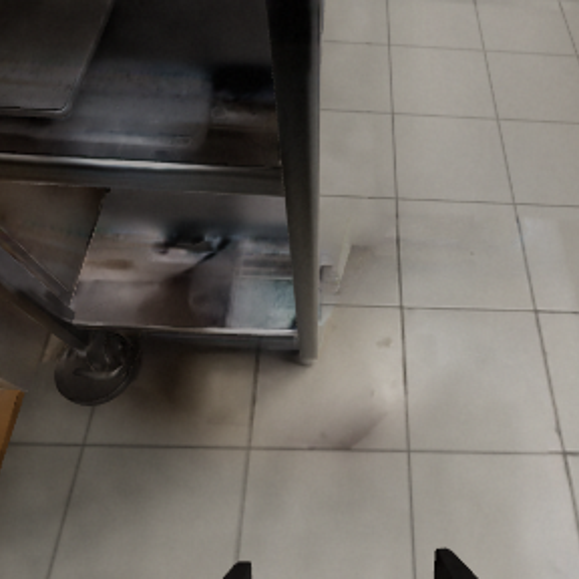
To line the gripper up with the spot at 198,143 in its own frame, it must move 0.119 meters up.
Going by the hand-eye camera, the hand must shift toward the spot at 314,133 up.
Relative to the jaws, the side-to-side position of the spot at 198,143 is 0.140 meters to the left.
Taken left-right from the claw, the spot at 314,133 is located 0.021 meters to the left.
